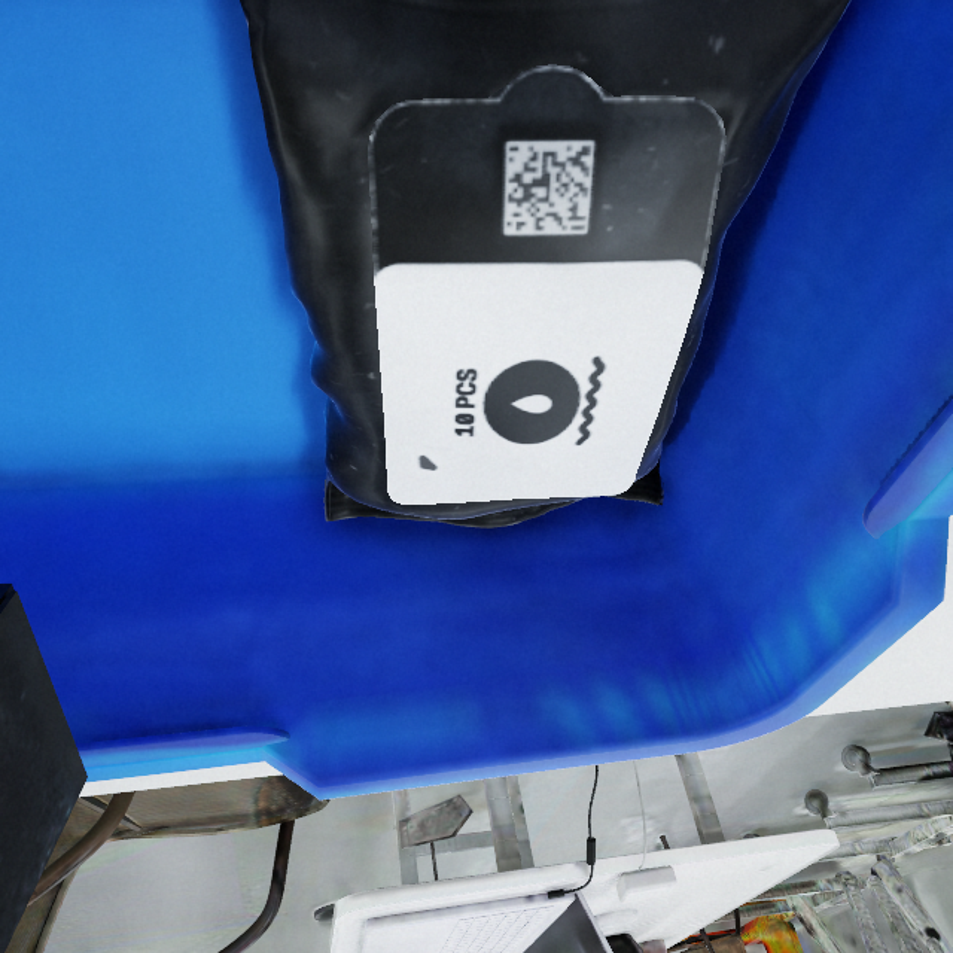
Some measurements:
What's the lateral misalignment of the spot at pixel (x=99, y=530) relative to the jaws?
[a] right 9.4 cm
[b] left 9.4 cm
[b] left 9.4 cm
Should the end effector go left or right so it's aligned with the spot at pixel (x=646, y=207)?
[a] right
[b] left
[a] right
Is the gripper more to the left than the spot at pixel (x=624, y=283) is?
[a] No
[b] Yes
[b] Yes
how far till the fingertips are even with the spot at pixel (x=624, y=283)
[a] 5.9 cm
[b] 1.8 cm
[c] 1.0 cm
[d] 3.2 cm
[a] 5.9 cm
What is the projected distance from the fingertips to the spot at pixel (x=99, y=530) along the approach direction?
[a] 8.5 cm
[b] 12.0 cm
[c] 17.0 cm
[a] 8.5 cm
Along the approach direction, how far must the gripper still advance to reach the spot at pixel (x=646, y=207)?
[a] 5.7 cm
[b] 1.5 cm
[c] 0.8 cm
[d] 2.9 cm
[a] 5.7 cm
